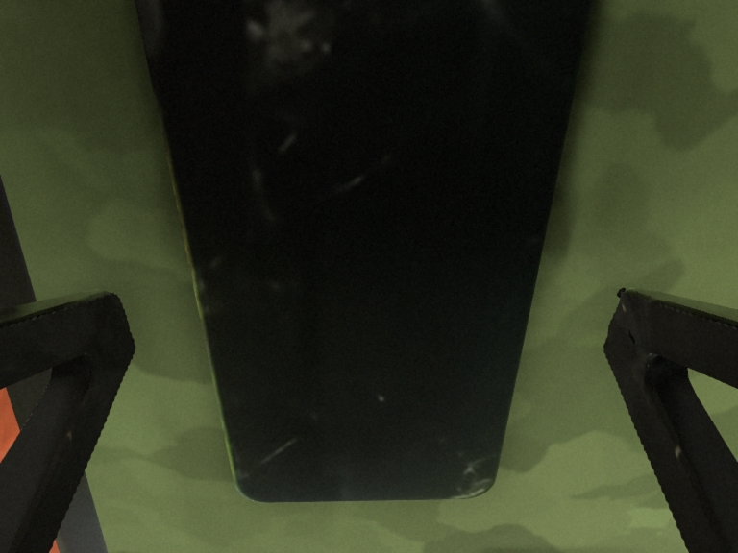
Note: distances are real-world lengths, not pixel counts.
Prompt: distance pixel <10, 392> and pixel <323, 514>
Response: approximately 0.093 metres

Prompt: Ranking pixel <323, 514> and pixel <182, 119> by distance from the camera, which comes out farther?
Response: pixel <323, 514>

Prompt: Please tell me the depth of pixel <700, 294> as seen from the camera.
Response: approximately 0.114 metres

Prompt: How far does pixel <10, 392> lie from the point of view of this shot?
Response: approximately 0.125 metres

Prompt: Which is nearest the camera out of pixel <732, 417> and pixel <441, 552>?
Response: pixel <732, 417>

